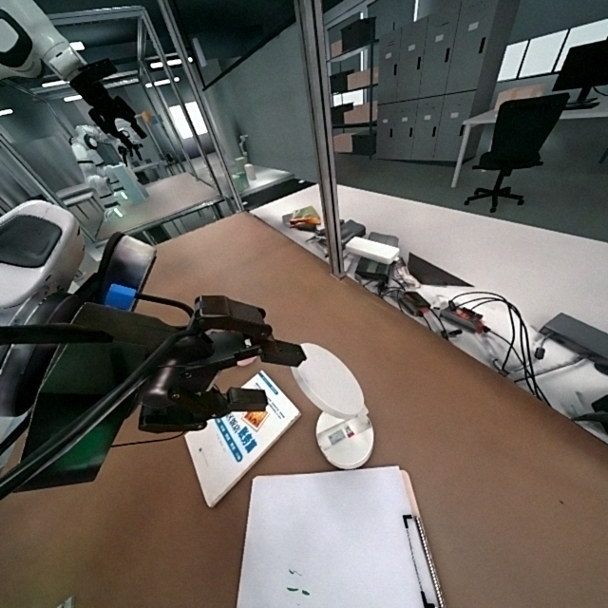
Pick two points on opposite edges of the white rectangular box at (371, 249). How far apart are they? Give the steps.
Physical size ≈ 22.2 cm
Opposite edges: (347, 242), (398, 257)
Apparent size = sqrt((398 - 347)^2 + (257 - 242)^2) = 53 px
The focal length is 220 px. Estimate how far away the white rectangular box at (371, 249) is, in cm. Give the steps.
Depth = focal length * physical size / apparent size = 220 * 22.2 / 53 = 92.2 cm
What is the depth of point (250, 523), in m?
0.40
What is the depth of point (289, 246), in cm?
115.9
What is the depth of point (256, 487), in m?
0.44
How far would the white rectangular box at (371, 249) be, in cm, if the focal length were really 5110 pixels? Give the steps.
Depth = focal length * physical size / apparent size = 5110 * 22.2 / 53 = 2140.4 cm
